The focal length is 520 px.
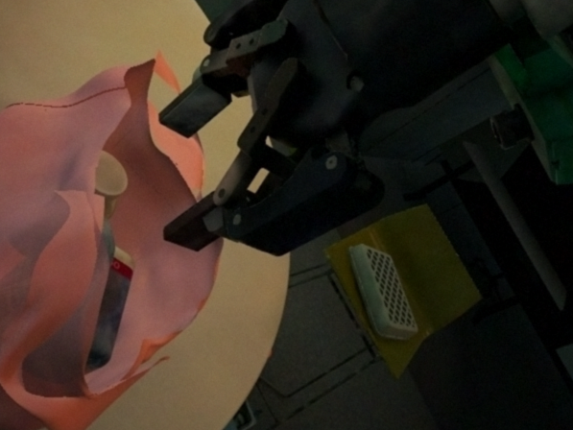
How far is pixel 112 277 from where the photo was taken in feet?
1.24

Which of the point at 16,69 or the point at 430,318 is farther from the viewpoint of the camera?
the point at 430,318

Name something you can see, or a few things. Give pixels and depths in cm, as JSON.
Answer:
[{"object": "pale basket", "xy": [393, 307], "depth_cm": 157.2}, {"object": "yellow square", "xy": [430, 252], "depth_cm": 178.8}]

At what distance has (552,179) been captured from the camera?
0.780ft

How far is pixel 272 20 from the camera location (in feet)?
0.89

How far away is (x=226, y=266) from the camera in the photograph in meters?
0.59

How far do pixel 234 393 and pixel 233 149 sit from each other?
13.63 inches

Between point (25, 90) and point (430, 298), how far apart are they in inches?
60.96

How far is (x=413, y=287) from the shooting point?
1808mm

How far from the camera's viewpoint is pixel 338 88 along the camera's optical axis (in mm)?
200

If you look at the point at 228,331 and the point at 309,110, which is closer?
the point at 309,110

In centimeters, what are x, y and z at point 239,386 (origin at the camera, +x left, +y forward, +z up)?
(4.6, 51.1, -16.8)

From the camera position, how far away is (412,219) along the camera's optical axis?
1.79 m

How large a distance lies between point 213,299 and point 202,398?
0.11 meters

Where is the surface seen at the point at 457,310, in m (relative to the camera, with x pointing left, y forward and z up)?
(-0.575, 1.754, -0.322)

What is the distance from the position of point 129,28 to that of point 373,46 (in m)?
0.57

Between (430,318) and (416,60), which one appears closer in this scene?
(416,60)

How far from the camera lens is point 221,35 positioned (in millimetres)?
273
